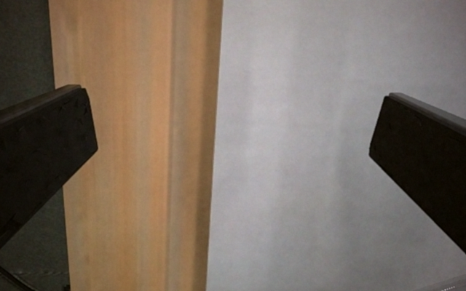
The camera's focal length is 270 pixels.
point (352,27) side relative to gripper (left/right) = Right
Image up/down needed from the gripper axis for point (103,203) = Down
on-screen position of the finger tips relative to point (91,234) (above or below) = Above
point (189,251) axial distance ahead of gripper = 0.067 m
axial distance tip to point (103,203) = 0.071 m
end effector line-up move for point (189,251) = Left: 0.034 m / down: 0.130 m
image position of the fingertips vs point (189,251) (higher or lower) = Higher
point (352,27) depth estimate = 0.159 m
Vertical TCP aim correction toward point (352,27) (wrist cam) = Up
